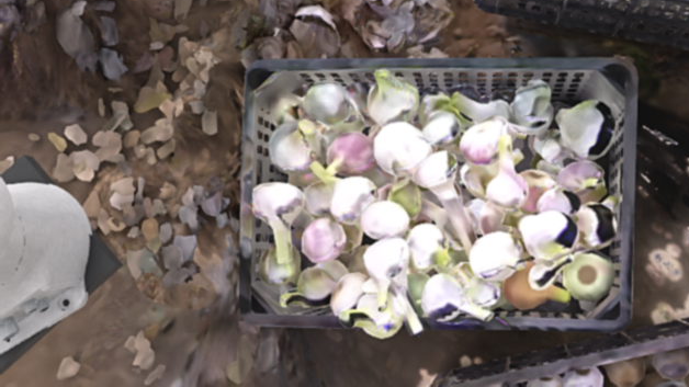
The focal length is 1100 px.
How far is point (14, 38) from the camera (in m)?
1.42
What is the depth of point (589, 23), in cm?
136.4
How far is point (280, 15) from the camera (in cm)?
142.8
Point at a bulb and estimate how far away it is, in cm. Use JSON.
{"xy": [433, 241], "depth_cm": 117.6}
